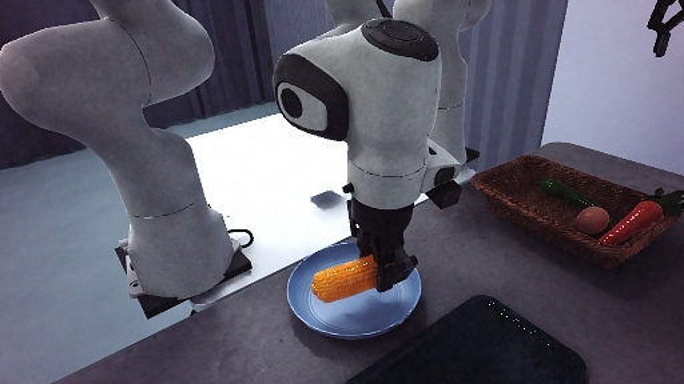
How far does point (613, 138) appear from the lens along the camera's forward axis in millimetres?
1609

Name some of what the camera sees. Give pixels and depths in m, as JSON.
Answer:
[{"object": "brown wicker basket", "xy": [520, 208], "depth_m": 0.686}, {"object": "green chili pepper", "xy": [571, 198], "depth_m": 0.759}, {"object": "pinkish brown egg", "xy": [599, 216], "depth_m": 0.668}, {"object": "orange red carrot", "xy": [651, 207], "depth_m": 0.645}]

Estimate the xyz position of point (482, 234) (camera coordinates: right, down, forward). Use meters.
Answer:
(0.253, 0.076, 0.735)

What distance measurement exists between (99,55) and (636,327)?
28.90 inches

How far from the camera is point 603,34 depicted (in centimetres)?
151.7

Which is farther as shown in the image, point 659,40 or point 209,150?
point 209,150

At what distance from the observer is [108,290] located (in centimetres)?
180.4

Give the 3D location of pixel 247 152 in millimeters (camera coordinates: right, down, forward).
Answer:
(-256, -107, 1112)

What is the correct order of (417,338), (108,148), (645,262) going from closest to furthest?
1. (108,148)
2. (417,338)
3. (645,262)

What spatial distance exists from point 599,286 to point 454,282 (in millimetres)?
208

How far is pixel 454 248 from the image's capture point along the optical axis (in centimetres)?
70.4

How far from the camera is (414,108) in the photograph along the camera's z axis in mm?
364

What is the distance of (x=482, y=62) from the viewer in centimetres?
203.6

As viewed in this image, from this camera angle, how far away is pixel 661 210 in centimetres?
64.3

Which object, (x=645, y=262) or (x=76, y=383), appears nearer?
(x=76, y=383)

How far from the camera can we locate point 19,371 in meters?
1.458

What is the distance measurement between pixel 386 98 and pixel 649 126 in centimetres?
157.9

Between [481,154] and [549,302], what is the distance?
69.30 inches
